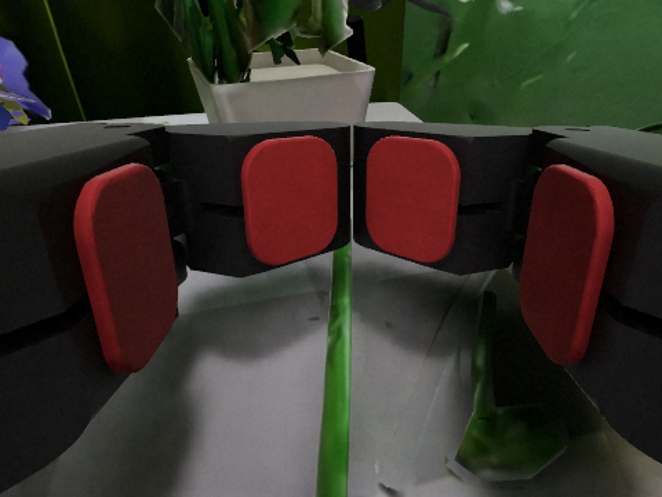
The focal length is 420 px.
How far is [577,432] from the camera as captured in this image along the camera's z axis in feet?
0.38

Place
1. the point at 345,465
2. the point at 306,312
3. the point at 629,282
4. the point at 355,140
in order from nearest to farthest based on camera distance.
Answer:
the point at 629,282 < the point at 345,465 < the point at 355,140 < the point at 306,312

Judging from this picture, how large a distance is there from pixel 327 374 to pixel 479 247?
59 mm

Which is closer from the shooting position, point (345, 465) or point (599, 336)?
point (599, 336)

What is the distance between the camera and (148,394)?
0.13 metres

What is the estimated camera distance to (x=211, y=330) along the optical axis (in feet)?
0.51

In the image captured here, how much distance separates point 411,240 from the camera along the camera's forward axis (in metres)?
0.12

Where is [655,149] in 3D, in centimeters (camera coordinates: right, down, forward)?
(5.8, -1.8, 7.1)

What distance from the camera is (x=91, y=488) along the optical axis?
0.11 m

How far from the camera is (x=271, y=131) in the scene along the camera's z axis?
11.2 centimetres

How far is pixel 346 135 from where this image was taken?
128 millimetres

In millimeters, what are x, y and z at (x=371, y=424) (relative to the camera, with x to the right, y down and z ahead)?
(12, 50, 121)

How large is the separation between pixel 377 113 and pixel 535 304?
0.954ft

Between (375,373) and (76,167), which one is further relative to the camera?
(375,373)

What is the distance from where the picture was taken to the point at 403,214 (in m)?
0.12

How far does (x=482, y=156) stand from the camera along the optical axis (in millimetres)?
105

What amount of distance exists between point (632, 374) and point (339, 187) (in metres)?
0.09

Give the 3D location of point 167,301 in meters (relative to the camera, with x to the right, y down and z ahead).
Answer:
(-0.033, 0.011, 0.089)

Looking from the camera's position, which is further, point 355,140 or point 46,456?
point 355,140

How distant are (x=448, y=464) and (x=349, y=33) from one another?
201 mm

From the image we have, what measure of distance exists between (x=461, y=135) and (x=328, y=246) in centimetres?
5.2

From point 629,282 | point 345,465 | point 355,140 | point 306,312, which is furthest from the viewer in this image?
point 306,312
